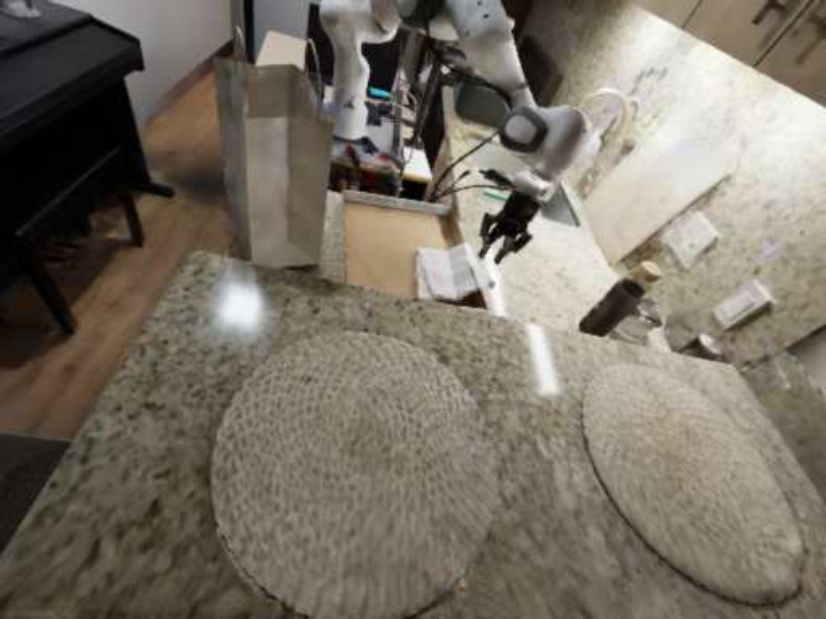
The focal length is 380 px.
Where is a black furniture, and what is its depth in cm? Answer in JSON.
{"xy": [42, 184], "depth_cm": 125.4}
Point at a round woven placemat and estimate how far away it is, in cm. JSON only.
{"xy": [662, 474], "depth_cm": 61.6}
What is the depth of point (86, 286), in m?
1.609
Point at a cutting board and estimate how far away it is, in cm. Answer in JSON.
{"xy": [652, 202], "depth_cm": 115.9}
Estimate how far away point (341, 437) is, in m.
0.507
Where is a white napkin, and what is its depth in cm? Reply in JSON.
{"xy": [452, 282], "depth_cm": 92.1}
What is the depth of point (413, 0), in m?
0.839
